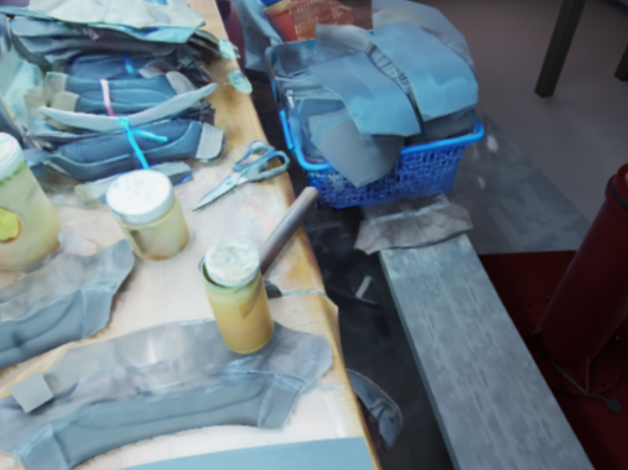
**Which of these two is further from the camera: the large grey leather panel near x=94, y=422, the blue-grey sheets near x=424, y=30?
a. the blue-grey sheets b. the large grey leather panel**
a. the blue-grey sheets

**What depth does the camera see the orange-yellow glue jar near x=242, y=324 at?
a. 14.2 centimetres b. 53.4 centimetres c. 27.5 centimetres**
b. 53.4 centimetres

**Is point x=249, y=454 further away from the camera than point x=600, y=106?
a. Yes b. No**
b. No

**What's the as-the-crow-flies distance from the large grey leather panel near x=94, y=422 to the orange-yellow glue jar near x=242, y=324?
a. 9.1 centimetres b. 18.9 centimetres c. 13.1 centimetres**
b. 18.9 centimetres

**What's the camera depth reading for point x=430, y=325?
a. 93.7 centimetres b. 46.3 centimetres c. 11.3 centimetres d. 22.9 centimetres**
a. 93.7 centimetres

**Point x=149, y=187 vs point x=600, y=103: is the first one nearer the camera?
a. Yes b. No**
a. Yes

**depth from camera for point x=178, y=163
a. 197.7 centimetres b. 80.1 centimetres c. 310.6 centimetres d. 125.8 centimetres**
b. 80.1 centimetres

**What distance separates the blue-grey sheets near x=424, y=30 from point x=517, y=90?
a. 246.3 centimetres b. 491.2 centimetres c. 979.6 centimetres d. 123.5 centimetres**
d. 123.5 centimetres

